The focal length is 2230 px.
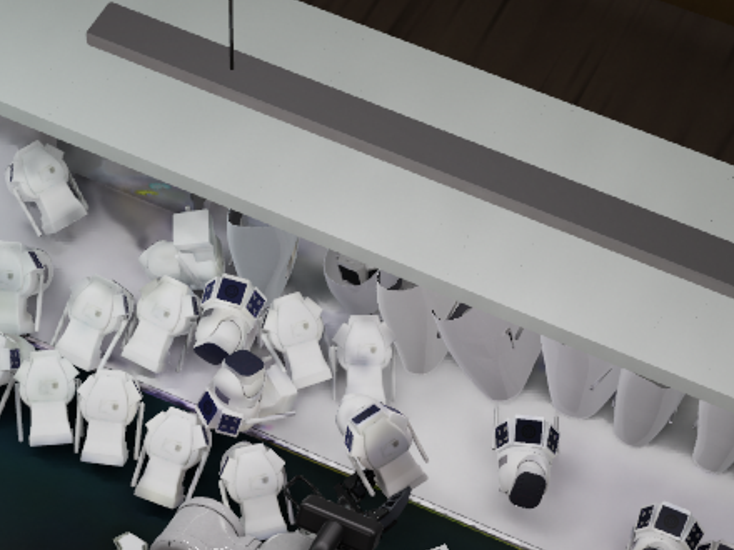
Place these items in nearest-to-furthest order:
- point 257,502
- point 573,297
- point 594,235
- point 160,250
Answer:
point 594,235 < point 573,297 < point 257,502 < point 160,250

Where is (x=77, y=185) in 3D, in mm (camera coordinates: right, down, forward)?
(-575, -177, 4419)

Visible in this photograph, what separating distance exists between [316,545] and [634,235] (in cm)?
71.5

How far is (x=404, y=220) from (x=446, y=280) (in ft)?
0.458

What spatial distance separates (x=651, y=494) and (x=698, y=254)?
1302mm

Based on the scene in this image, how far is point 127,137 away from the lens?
3.805 meters

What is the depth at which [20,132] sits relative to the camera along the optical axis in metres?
4.494

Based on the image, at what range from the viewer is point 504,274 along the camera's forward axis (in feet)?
12.025

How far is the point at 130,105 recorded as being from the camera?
384.7 cm

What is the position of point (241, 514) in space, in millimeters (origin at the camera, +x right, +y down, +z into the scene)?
(-227, 432, 4020)

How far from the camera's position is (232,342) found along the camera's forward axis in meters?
4.055

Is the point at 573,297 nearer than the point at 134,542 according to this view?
Yes

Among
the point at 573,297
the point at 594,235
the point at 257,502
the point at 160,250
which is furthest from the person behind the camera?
the point at 160,250

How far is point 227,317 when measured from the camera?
4.061m

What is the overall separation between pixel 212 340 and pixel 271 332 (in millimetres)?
114

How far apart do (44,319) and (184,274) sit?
0.281m

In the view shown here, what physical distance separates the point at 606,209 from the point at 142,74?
127.3 centimetres

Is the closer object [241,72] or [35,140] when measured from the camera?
[241,72]

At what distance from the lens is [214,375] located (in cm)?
416.6

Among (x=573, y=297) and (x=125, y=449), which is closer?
(x=573, y=297)

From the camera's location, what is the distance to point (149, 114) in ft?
12.591

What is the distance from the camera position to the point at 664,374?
140.69 inches

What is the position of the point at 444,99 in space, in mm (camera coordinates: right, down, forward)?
(135, -307, 3885)
